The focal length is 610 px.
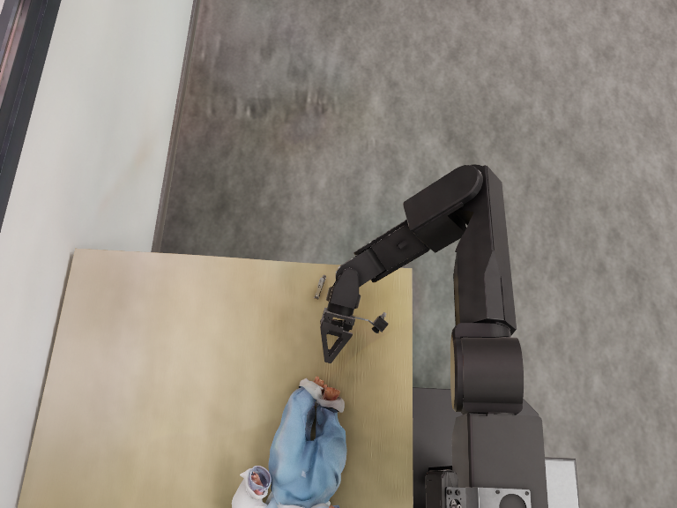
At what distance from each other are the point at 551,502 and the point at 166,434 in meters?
0.783

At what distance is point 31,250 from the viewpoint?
4.107 feet

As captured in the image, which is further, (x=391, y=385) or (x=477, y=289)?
(x=391, y=385)

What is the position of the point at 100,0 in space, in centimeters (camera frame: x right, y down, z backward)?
(-59.7, -63.7, -153.5)

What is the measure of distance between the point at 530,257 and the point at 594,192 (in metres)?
0.400

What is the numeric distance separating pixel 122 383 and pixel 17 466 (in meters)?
0.256

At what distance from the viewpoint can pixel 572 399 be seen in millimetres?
2130

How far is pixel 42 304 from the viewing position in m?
1.321

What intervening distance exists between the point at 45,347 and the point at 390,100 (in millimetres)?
1673

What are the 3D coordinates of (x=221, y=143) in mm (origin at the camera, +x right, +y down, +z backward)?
(-460, -435, -2402)

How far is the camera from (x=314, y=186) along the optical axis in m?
2.359

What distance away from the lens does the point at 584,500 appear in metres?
2.017

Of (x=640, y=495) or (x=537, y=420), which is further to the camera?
(x=640, y=495)

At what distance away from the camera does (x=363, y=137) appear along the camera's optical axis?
8.025 feet

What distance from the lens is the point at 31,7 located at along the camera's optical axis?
1.197 meters

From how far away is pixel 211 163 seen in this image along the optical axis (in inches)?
93.25

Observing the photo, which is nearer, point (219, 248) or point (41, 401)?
point (41, 401)

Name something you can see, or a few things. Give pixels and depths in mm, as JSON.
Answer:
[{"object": "baby doll", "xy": [311, 483], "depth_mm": 1206}]
